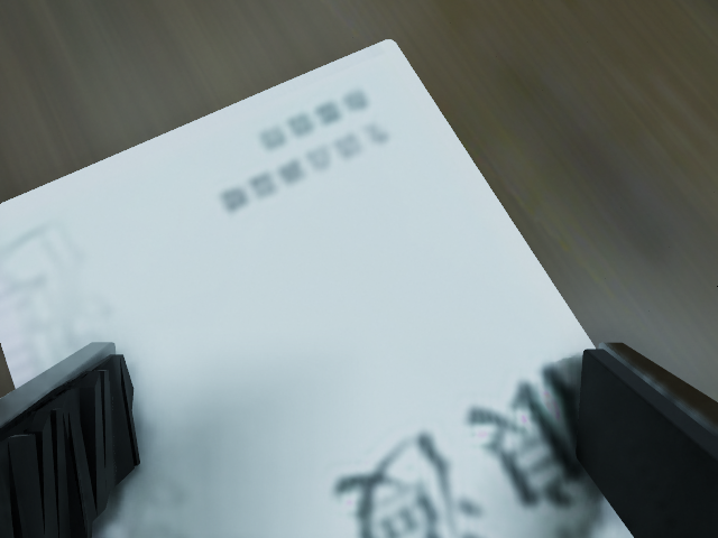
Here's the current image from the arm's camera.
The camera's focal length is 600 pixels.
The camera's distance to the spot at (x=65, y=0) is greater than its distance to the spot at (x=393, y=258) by 2.1 cm.
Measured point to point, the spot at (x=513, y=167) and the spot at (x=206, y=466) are 7.9 cm apart.
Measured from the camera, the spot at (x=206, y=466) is 9.9 cm away.
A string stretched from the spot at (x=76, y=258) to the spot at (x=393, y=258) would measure 5.8 cm.
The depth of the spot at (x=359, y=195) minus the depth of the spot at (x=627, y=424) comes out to 3.5 cm.
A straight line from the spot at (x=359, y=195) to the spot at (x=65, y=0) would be 8.1 cm long.
